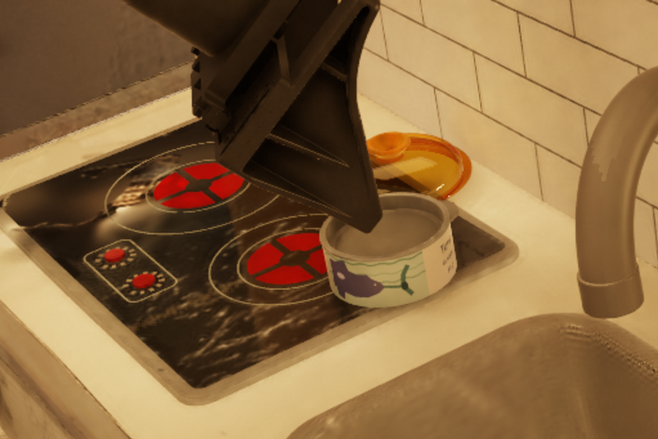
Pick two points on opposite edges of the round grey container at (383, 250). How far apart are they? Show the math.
True size ≈ 6.4 cm
Edge pixels: (325, 264), (451, 235)
Size in pixels = √((451 − 325)² + (264 − 235)²) = 129 px
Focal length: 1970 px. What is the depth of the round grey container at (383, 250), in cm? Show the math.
Distance from the camera = focal length × true size ÷ size in pixels = 1970 × 6.4 ÷ 129 = 97.7 cm
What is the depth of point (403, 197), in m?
1.003
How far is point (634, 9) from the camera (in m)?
0.894
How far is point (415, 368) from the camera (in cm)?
91.2
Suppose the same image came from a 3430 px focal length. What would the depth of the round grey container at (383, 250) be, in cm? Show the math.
Distance from the camera = focal length × true size ÷ size in pixels = 3430 × 6.4 ÷ 129 = 170.2 cm
